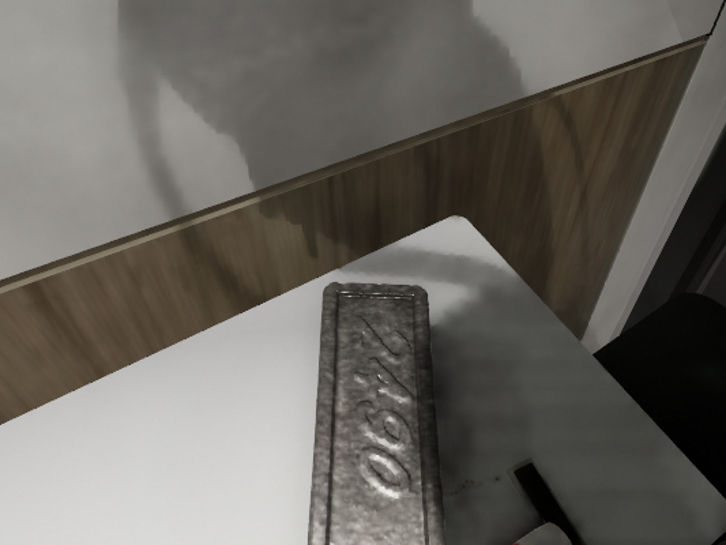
- What is the depth value of the spot at pixel (175, 275)?
- About 18.0 in
- What is the depth value of the spot at pixel (692, 435)?
- About 11.7 in
- What is the depth value of the spot at pixel (202, 218)?
- About 17.3 in
